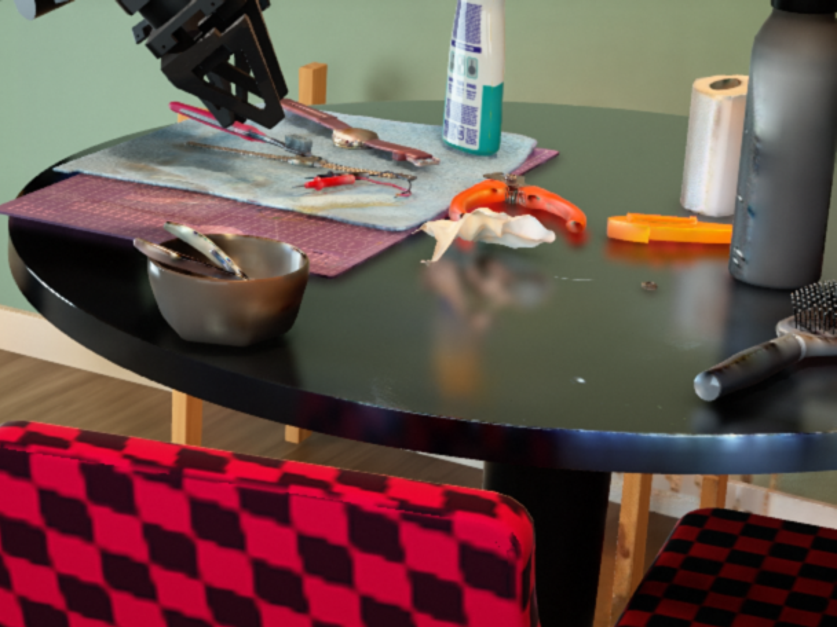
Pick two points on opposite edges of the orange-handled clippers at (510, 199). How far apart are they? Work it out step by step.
Real size ≈ 9.6 cm
Edge pixels: (457, 194), (576, 206)
Size in pixels = sqrt((576 - 457)^2 + (206 - 194)^2) = 120 px
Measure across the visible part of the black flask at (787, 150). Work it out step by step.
Real size ≈ 20.2 cm
Edge pixels: (773, 288), (803, 13)
Size in pixels = sqrt((803 - 773)^2 + (288 - 13)^2) = 277 px
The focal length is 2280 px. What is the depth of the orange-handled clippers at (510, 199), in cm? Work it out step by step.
Depth = focal length * real size / size in pixels = 2280 * 9.6 / 120 = 182.4 cm
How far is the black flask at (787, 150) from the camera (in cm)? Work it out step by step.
Depth = focal length * real size / size in pixels = 2280 * 20.2 / 277 = 166.3 cm
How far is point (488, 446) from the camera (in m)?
1.401
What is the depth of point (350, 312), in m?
1.585
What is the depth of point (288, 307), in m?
1.501
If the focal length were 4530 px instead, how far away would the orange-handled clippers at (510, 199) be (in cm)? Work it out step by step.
Depth = focal length * real size / size in pixels = 4530 * 9.6 / 120 = 362.4 cm
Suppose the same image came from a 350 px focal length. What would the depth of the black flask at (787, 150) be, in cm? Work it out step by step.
Depth = focal length * real size / size in pixels = 350 * 20.2 / 277 = 25.5 cm
